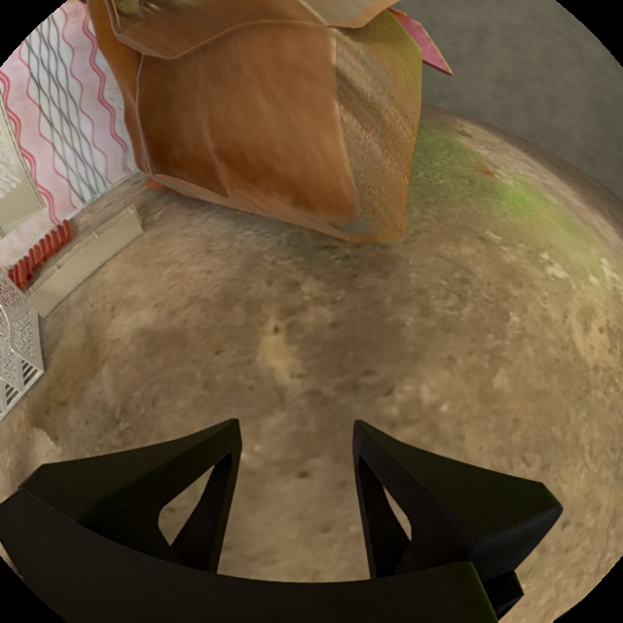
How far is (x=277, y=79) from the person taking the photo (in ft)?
0.921

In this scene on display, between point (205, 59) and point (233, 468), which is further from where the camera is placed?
point (205, 59)

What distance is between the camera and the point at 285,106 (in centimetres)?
31.2

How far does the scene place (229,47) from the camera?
26.9 cm

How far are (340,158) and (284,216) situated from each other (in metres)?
0.211

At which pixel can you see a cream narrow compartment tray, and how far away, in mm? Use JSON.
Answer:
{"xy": [112, 242], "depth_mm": 564}

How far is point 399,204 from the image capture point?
48.5cm

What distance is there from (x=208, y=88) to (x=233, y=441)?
1.746 feet

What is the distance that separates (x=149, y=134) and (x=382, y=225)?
0.560m

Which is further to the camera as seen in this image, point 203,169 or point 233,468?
point 203,169

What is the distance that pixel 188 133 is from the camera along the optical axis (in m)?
0.444

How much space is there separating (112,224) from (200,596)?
0.821 meters

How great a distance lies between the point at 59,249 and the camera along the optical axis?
0.625 meters

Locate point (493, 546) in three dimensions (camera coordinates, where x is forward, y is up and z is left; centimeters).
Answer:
(2.1, -3.1, -2.4)

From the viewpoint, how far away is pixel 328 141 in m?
0.346

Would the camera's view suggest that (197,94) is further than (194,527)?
Yes

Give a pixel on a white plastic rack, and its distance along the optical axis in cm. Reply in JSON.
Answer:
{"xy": [17, 350], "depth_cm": 30.4}

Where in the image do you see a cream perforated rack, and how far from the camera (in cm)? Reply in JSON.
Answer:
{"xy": [26, 201], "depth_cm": 19.2}

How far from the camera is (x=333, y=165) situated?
383 mm

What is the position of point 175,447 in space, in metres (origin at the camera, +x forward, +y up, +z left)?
(0.055, -0.033, 0.033)
